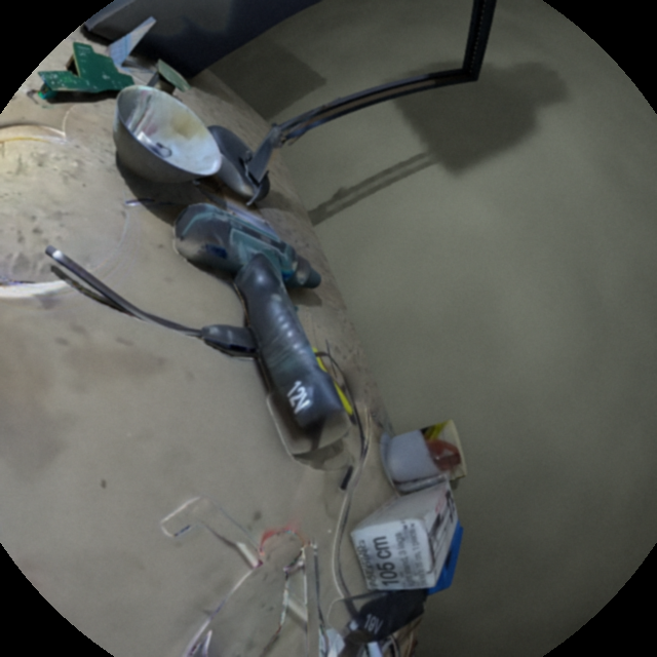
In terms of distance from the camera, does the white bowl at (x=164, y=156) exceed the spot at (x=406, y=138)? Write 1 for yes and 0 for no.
0
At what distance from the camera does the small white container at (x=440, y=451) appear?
About 31.5 cm.
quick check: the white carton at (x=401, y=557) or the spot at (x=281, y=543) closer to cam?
The spot at (x=281, y=543).
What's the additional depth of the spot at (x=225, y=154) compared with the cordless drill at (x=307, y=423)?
About 8.0 cm.
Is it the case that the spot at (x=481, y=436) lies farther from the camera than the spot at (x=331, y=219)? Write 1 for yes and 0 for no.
0
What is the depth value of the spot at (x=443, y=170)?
About 44.3 cm.
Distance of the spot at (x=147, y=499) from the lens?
About 8.8 cm.
